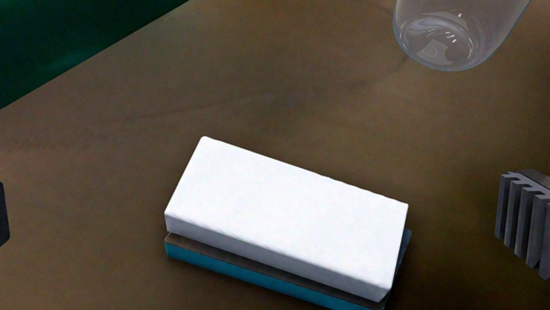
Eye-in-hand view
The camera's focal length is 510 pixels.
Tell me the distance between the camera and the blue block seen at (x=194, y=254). 24cm or so.
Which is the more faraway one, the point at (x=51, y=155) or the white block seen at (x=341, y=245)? I think the point at (x=51, y=155).
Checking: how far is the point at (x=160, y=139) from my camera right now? The camera is 29cm from the point at (x=160, y=139).
